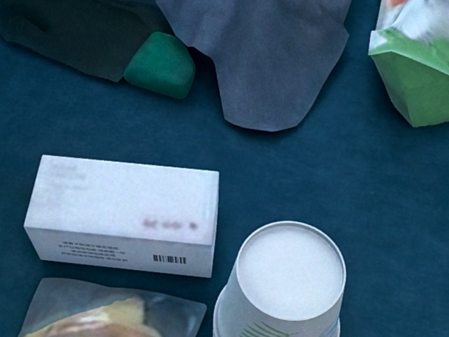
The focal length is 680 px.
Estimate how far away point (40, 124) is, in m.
0.581
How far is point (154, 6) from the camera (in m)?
0.622
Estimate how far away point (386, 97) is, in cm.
56.6
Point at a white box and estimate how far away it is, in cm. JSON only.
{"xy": [173, 230], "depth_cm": 45.9}
